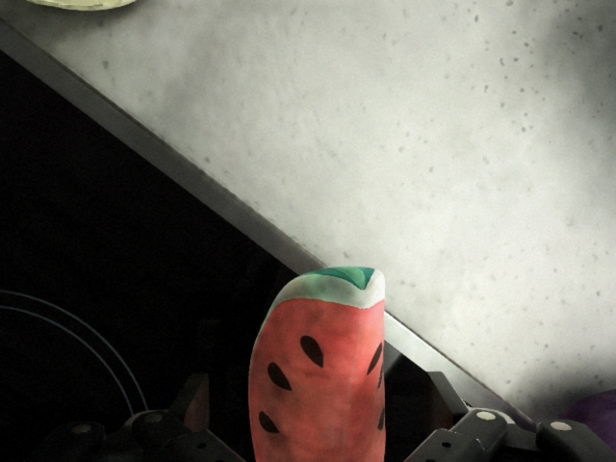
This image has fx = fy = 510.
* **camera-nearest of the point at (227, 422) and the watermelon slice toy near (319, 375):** watermelon slice toy near (319, 375)
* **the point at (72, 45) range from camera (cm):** 21.0
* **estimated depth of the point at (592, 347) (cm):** 22.6
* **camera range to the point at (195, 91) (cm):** 21.2
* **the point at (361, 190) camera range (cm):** 21.8
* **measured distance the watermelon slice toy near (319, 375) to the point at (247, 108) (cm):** 11.3
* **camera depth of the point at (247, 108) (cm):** 21.4
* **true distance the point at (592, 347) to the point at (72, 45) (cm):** 25.6
